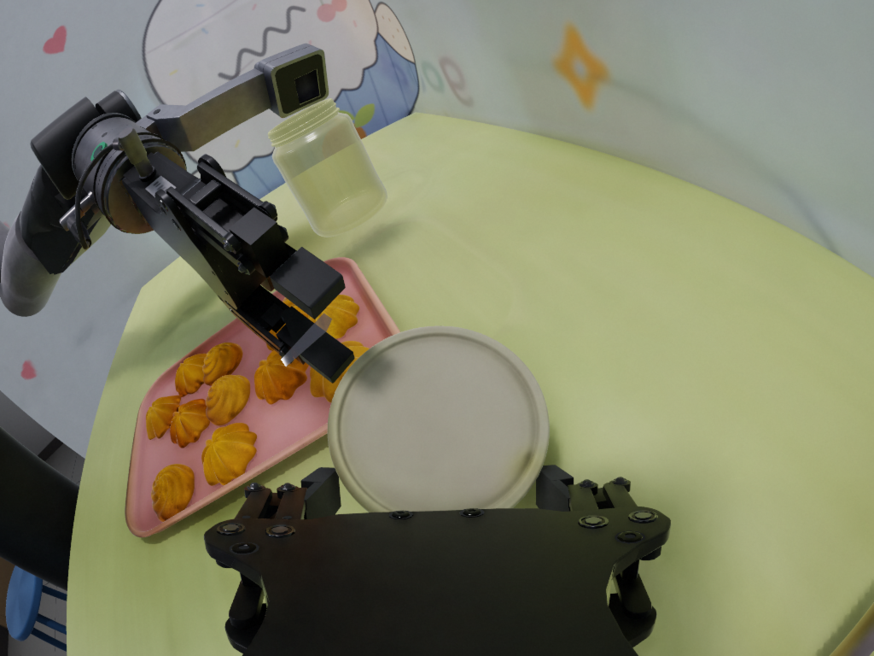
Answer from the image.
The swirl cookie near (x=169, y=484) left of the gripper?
yes
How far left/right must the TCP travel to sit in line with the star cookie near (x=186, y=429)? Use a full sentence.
Measured left/right from the fingertips, the star cookie near (x=186, y=429) sits 17.6 cm to the left.
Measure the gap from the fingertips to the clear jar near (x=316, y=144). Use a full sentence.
The Euclidean distance from the gripper fingertips to the clear jar near (x=316, y=144) is 29.9 cm.
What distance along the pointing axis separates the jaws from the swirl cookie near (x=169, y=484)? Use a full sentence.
In the pointing direction, the distance still to close between the jaws and the swirl cookie near (x=169, y=484) is 6.9 cm.
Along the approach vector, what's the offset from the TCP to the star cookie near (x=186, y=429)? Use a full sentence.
The gripper's remaining advance to be level with the star cookie near (x=186, y=429) is 10.3 cm.
